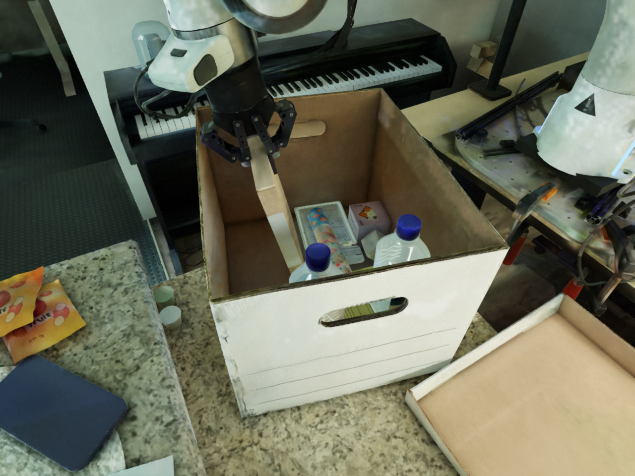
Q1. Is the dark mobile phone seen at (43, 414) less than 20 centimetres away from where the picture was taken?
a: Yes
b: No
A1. b

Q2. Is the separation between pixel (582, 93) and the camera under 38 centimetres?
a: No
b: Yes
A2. a

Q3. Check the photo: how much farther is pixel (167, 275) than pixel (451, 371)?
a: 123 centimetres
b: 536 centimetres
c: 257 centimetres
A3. a

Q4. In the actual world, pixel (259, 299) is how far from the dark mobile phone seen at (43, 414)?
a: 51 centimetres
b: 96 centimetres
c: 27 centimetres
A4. c

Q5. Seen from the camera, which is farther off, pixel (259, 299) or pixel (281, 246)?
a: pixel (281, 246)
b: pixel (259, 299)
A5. a

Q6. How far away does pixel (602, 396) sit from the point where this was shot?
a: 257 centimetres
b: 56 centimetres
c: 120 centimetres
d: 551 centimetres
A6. b

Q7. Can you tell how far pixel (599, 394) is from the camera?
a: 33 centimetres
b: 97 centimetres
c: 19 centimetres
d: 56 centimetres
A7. d

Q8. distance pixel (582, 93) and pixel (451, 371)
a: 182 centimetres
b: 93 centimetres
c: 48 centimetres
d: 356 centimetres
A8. c

